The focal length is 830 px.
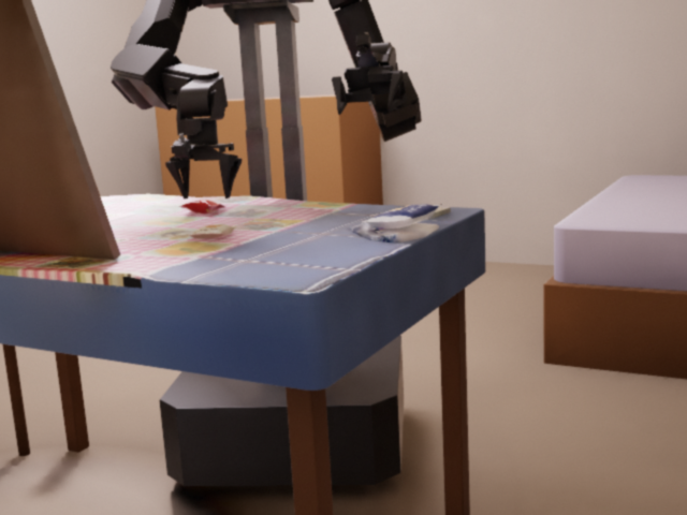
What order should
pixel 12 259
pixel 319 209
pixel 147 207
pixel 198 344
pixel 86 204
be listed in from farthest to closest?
pixel 147 207 → pixel 319 209 → pixel 12 259 → pixel 86 204 → pixel 198 344

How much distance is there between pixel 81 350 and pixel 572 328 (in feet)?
6.344

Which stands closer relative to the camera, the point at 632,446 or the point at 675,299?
the point at 632,446

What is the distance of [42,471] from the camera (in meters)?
2.306

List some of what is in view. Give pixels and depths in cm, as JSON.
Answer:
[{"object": "blue white snack pack", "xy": [423, 211], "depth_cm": 148.7}]

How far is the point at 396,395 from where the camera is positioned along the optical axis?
2045 millimetres

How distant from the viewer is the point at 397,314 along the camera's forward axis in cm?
136.2

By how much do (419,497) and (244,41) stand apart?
122.5 centimetres

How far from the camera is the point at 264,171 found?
215.9 centimetres

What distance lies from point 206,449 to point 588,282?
57.19 inches

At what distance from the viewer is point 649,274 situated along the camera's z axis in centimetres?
271.3

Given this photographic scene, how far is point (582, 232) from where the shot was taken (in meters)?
2.787

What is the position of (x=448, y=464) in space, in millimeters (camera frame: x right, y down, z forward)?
(233, 460, 1841)

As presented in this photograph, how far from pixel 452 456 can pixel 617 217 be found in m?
1.458

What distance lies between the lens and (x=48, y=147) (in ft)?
4.481

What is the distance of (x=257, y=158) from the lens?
7.066ft

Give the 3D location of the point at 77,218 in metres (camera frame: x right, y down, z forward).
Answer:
(-0.456, -0.067, 1.420)
